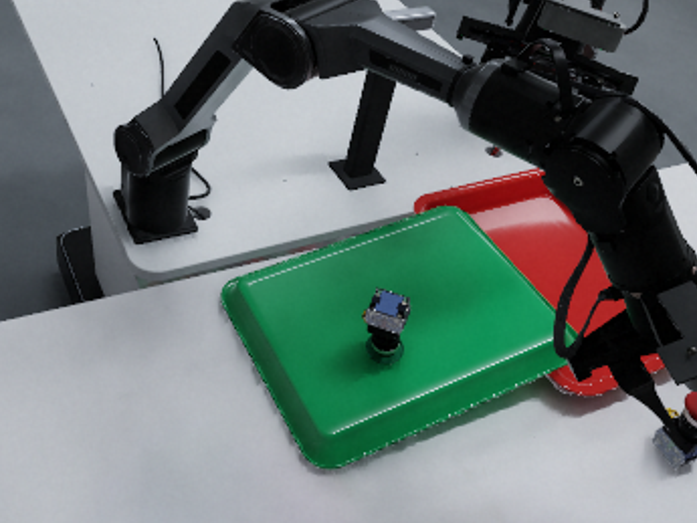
Q: Straight-line distance, the green button at (390, 350) to the red button at (693, 439)?
A: 30.1 cm.
Q: How far is it from pixel (112, 425) over to pixel (435, 471)?
A: 30.4 cm.
Q: What is the distance between the camera and the red button at (693, 439)?
A: 85.5 cm.
Q: What's the z-distance of pixel (435, 471) from the camera?
A: 81.3 cm.
Q: How far does the camera sit from the green tray at (459, 364)?
A: 84.7 cm.
